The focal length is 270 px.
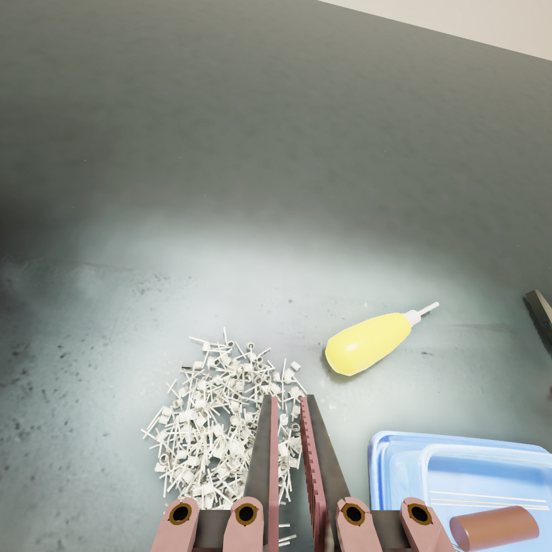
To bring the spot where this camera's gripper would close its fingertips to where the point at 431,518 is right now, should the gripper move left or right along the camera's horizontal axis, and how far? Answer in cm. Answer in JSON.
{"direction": "right", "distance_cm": 3.6}

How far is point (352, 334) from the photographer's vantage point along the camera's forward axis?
0.159 metres

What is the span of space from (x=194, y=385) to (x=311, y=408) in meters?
0.065

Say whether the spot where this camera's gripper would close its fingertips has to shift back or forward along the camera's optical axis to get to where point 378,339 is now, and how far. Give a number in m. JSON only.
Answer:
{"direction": "forward", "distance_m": 0.019}

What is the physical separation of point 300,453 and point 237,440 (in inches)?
1.40

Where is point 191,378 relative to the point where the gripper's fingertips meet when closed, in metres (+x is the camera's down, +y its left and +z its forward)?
(-0.015, 0.054, 0.011)

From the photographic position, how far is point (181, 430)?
0.451ft

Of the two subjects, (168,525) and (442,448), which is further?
(442,448)

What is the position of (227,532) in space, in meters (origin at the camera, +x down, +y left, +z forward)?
(0.067, 0.013, 0.071)

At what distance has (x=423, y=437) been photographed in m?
0.157

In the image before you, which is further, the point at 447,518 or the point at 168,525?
the point at 447,518

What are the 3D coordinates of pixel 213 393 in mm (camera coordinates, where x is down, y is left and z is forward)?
(64, 34, 147)

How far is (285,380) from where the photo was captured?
160 mm

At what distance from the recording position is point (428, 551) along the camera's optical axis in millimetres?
67

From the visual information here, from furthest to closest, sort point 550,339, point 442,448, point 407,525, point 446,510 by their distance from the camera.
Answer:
point 550,339 > point 446,510 > point 442,448 > point 407,525

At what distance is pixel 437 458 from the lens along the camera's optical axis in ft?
0.498

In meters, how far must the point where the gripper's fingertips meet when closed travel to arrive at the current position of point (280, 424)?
0.017

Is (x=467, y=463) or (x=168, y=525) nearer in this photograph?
(x=168, y=525)

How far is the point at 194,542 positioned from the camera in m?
0.073

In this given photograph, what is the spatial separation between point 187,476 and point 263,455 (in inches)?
2.10

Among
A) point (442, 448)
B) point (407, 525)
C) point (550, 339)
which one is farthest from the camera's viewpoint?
point (550, 339)

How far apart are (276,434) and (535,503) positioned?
159 millimetres

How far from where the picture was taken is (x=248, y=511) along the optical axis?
0.078 meters

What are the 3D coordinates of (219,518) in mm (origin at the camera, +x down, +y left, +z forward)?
(71, 16, 79)

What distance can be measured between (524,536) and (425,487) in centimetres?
7.2

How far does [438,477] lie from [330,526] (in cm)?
10.9

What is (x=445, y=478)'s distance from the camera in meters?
0.149
